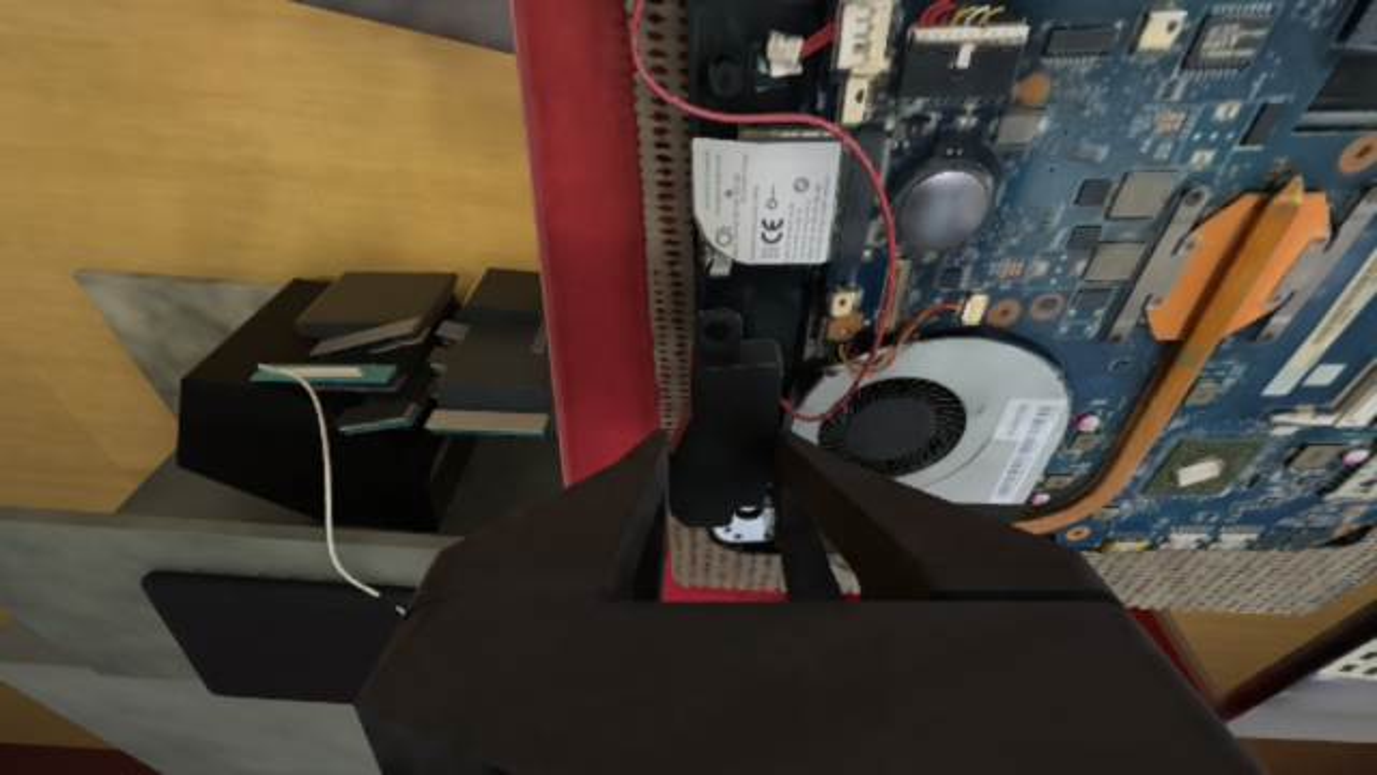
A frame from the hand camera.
Does the black laptop speaker at 706,478 measure wider than 0.93 cm across?
[A] Yes [B] No
A
how far away is the black laptop speaker at 706,478 from the flat black rectangle at 267,651
[A] 186.6 cm [B] 98.7 cm
B
Please report the distance between the lens and the black laptop speaker at 706,478.
[A] 13.6 cm [B] 21.6 cm [C] 8.5 cm
A
